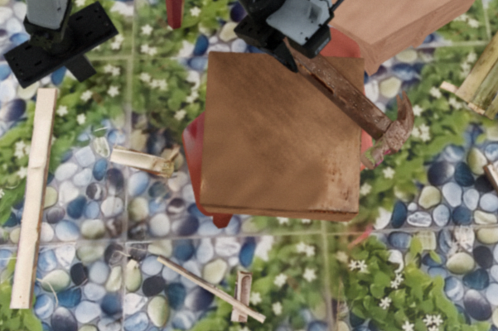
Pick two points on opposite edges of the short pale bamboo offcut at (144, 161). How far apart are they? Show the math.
Real size ≈ 13.7 cm
Edges: (111, 152), (173, 170)
Size in pixels = √((173 − 111)² + (170 − 152)²) = 65 px
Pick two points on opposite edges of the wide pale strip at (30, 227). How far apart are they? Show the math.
Real size ≈ 44.7 cm
Edges: (20, 308), (49, 88)
Size in pixels = √((49 − 20)² + (308 − 88)²) = 222 px
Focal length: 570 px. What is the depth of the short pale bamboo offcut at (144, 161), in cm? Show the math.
Distance = focal length × real size / size in pixels = 570 × 13.7 / 65 = 120.1 cm
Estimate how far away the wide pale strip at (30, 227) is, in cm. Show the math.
Distance = focal length × real size / size in pixels = 570 × 44.7 / 222 = 114.8 cm
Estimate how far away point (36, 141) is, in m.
1.20
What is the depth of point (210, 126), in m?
0.84
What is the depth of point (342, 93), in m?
0.80
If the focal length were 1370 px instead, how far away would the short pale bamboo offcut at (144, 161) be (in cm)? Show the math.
Distance = focal length × real size / size in pixels = 1370 × 13.7 / 65 = 288.8 cm
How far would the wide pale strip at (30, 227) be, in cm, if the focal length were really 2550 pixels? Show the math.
Distance = focal length × real size / size in pixels = 2550 × 44.7 / 222 = 513.4 cm
